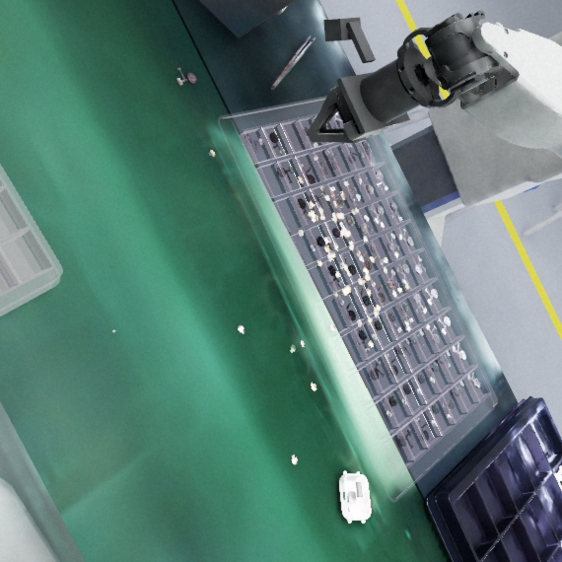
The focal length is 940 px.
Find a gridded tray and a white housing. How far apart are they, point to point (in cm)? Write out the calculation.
Gridded tray: pixel (265, 167), depth ≈ 105.0 cm
White housing: pixel (351, 501), depth ≈ 97.2 cm
Offset in the image plane ≈ 36.4 cm
Depth offset = 105.0 − 97.2 = 7.8 cm
Distance = √(offset in the image plane² + depth offset²) = √(36.4² + 7.8²) = 37.2 cm
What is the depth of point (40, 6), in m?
0.882
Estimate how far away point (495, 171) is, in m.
1.402
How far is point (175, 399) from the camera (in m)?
0.844
